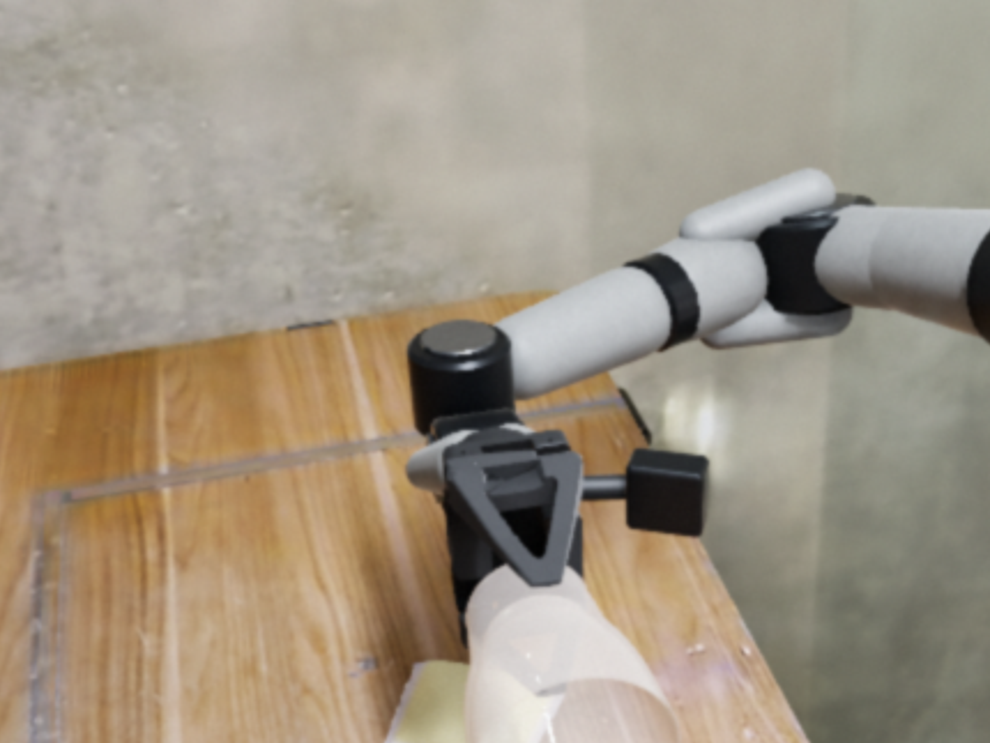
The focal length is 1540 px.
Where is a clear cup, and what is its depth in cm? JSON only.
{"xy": [613, 728], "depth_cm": 71.8}
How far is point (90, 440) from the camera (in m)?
1.312
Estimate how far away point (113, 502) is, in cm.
123.3
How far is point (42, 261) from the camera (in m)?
1.381
